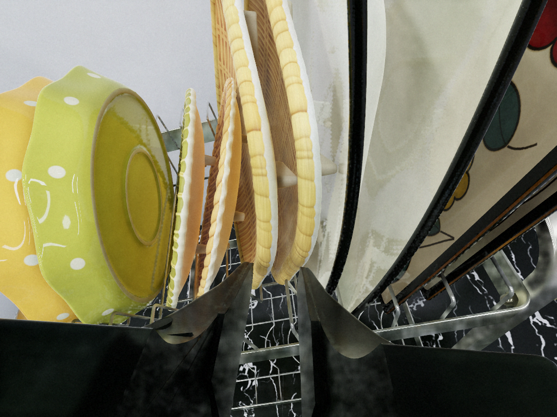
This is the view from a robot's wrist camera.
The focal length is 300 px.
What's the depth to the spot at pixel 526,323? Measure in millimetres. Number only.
480
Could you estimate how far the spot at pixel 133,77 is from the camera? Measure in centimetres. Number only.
43.8
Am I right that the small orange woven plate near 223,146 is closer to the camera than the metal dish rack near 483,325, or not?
yes
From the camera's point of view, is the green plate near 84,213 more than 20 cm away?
no
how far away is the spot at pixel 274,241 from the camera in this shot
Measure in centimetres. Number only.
13.2
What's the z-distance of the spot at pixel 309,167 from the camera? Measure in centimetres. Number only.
11.4
